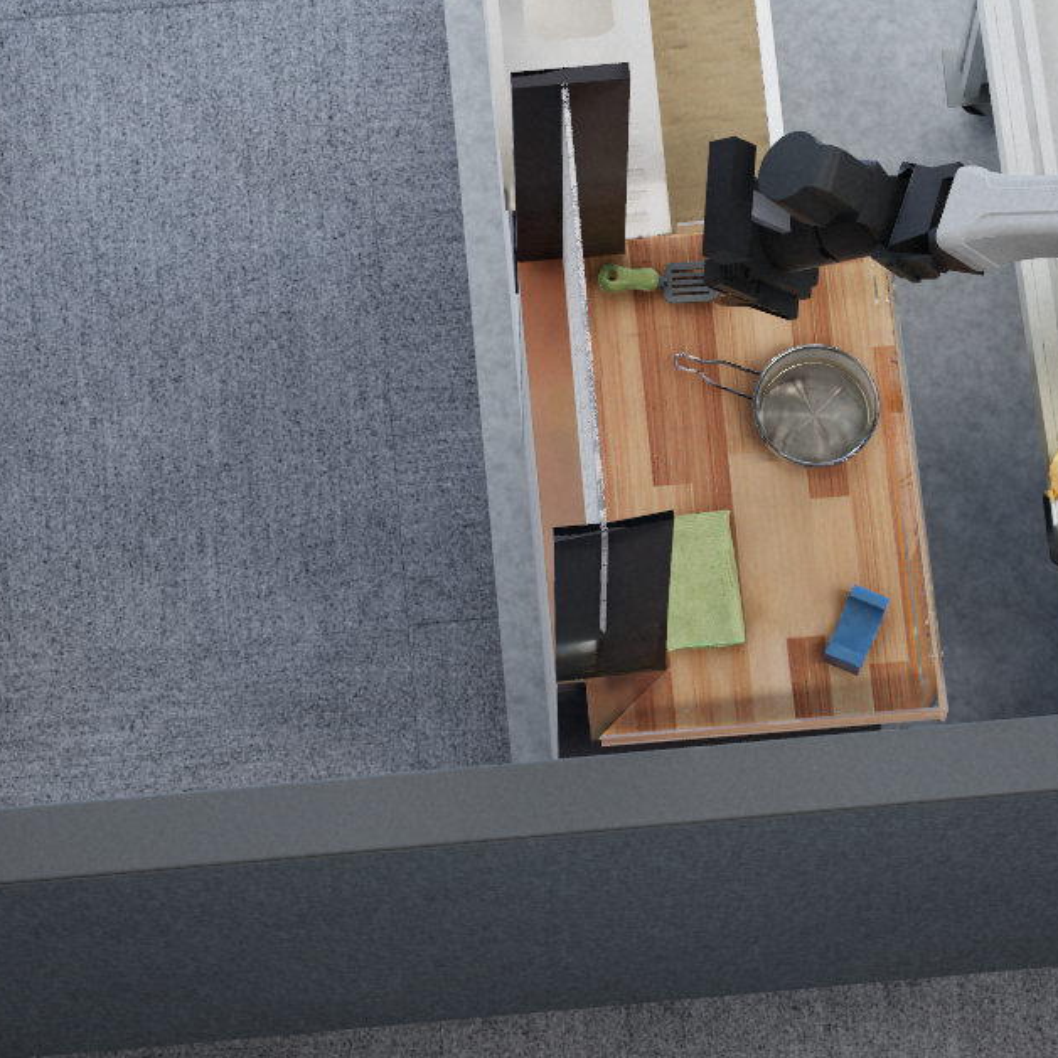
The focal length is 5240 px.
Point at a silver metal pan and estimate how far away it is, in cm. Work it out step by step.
Position in the image: (792, 398)
Opposite edges: (753, 419), (820, 343)
Span in the image = √((820 − 753)² + (419 − 343)²) = 101 px
Actual span ≈ 8.1 cm
Distance from the camera = focal length × actual span / span in the image = 5240 × 8.1 / 101 = 420.2 cm
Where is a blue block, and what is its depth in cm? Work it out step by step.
Position in the image: (858, 627)
Opposite edges: (839, 668), (872, 591)
Span in the image = √((872 − 839)² + (668 − 591)²) = 84 px
Actual span ≈ 6.5 cm
Distance from the camera = focal length × actual span / span in the image = 5240 × 6.5 / 84 = 405.5 cm
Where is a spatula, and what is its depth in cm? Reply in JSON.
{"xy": [654, 280], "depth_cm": 411.5}
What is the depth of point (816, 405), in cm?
410.2
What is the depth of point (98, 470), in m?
4.68
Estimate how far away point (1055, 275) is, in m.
4.14
